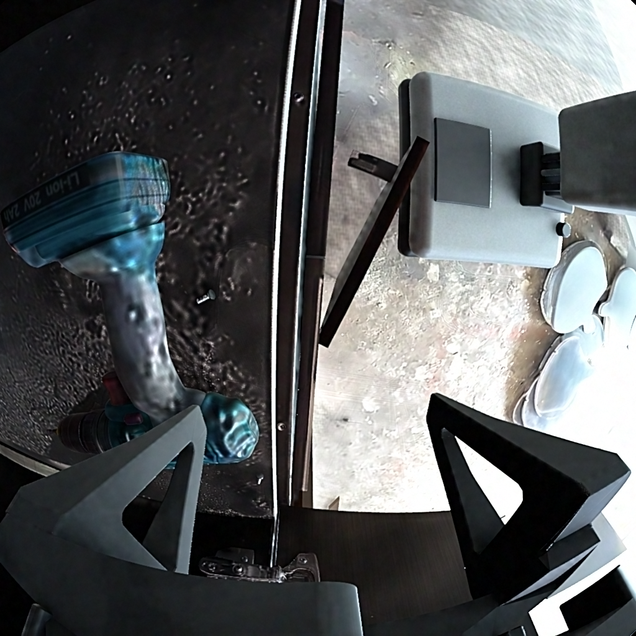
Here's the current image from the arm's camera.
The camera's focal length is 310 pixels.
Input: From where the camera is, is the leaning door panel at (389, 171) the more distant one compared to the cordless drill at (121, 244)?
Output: yes
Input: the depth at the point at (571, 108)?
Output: 27.9 cm
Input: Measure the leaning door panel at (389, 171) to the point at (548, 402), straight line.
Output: 115.8 cm
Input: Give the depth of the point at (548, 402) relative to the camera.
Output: 97.3 cm
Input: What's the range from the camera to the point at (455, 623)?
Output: 4.6 cm
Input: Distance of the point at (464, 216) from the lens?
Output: 62.8 cm
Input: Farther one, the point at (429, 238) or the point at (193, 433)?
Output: the point at (429, 238)
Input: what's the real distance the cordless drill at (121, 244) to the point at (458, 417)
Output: 16.5 cm
